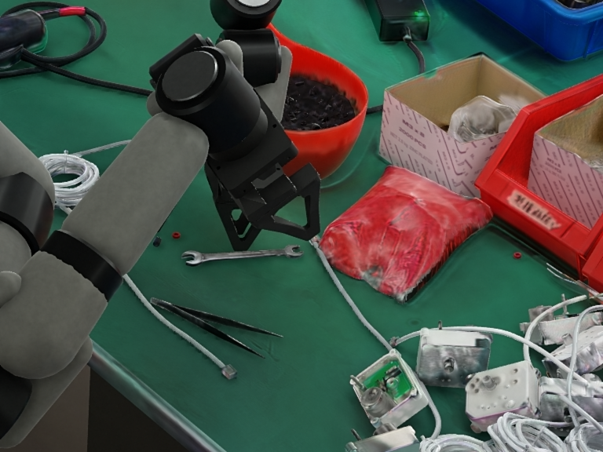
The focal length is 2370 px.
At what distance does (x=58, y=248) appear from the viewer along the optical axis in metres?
1.730

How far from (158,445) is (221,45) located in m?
0.953

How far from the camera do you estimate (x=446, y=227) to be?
2412 mm

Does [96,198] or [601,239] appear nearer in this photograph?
[96,198]

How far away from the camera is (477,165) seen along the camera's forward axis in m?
2.486

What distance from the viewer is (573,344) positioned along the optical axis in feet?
7.273

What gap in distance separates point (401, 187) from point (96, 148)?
326 mm

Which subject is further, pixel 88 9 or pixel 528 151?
pixel 88 9

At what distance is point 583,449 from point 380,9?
77.8 centimetres

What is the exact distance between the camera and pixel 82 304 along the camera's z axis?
5.646ft

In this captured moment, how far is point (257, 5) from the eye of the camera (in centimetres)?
225.0

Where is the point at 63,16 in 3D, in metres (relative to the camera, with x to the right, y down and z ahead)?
(-0.269, -0.238, 2.684)

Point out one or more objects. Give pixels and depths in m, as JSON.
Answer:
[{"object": "white cable coil", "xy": [518, 442], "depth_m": 2.119}, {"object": "silver wrench", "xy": [212, 256], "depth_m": 2.389}]

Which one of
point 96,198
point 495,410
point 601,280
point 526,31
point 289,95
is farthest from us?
point 526,31

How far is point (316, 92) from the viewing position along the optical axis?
255.8 cm

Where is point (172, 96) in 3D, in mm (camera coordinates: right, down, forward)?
(-96, -96, 1768)

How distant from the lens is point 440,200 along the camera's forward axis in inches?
96.19

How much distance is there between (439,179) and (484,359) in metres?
0.318
